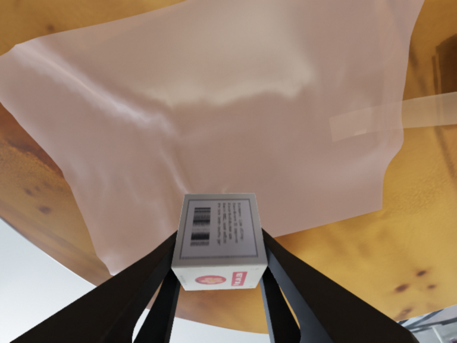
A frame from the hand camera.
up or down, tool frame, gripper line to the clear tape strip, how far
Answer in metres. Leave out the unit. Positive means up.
+0.071
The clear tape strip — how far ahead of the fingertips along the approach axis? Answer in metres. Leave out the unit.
0.018
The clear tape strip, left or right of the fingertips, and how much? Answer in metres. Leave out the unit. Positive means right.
+0.132
